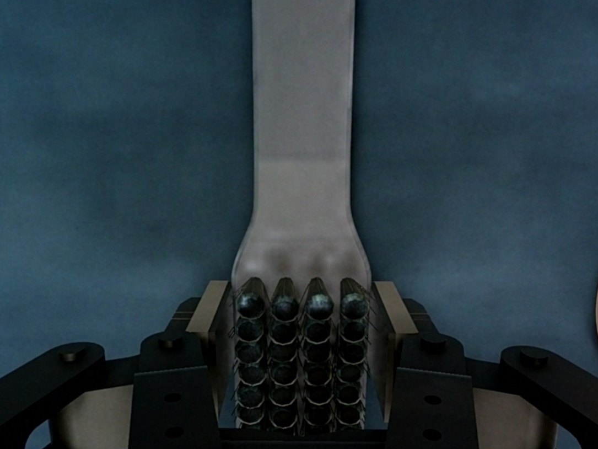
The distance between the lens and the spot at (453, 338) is 11.6cm.
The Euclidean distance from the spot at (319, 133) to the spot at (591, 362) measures 11.4cm.
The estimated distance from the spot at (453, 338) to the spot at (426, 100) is 7.1cm.
